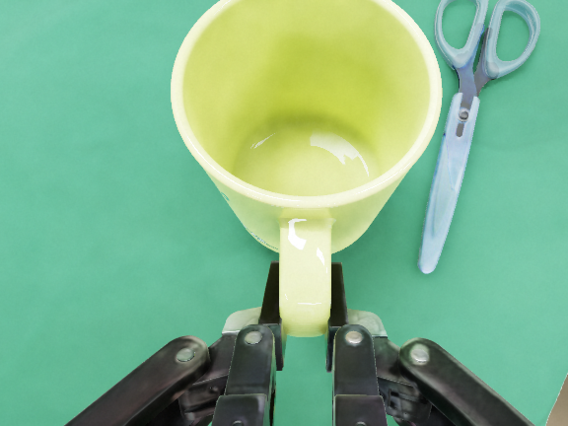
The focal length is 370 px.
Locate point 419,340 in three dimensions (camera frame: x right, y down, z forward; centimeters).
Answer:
(4.0, 3.8, 10.4)

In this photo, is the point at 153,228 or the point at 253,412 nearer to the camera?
the point at 253,412

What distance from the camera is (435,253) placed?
0.201m

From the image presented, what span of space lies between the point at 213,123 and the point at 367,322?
102 millimetres

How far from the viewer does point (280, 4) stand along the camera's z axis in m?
0.135

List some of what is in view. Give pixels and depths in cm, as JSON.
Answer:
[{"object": "blue scissors", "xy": [462, 59], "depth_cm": 21.7}, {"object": "yellow cup", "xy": [367, 107], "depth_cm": 17.8}]

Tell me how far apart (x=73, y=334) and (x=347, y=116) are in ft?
0.609

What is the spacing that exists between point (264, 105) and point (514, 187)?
15.4 centimetres

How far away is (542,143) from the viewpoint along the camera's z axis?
21.1 cm

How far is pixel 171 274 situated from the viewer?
0.682ft

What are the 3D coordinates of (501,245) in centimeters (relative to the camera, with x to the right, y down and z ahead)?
(12.6, 1.9, 20.2)

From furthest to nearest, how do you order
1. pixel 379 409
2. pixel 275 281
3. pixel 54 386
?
pixel 54 386, pixel 275 281, pixel 379 409

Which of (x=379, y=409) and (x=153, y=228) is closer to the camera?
(x=379, y=409)

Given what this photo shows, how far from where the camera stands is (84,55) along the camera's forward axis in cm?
24.2

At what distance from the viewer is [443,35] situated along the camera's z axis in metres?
0.228

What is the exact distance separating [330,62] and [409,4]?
0.371 ft

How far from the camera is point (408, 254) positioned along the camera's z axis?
0.675ft

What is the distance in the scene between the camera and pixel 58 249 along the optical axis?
0.208 metres
